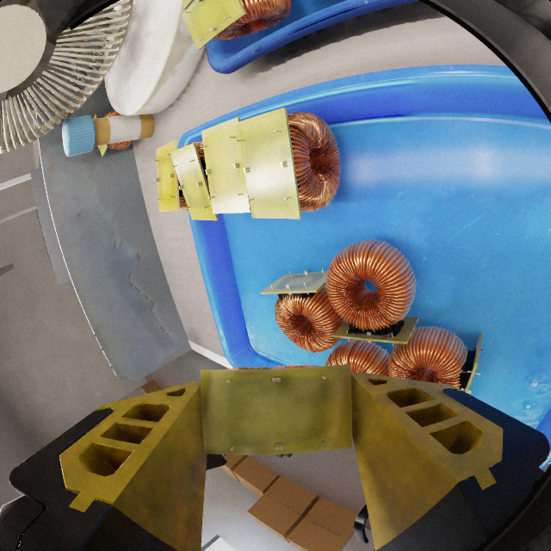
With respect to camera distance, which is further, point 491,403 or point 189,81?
point 189,81

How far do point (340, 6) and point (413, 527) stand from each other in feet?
0.62

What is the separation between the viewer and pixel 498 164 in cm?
9.2

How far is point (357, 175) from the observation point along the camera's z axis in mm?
146

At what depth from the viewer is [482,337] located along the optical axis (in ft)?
0.42

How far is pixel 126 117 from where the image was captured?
9.05 inches

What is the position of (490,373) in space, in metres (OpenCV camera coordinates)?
(0.143, 0.065, 0.129)

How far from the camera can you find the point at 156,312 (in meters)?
0.37

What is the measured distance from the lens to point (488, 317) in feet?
0.40

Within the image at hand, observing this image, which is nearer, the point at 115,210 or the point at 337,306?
the point at 337,306

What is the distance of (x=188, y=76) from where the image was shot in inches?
7.43

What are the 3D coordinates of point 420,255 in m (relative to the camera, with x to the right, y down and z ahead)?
(0.084, -0.012, 0.140)

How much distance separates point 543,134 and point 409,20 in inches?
3.61

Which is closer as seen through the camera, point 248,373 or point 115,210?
point 248,373

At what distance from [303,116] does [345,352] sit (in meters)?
0.15

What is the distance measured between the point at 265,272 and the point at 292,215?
11.5 centimetres

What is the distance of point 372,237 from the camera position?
156 mm

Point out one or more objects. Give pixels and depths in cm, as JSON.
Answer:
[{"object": "coil", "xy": [276, 399], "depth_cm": 8.0}]
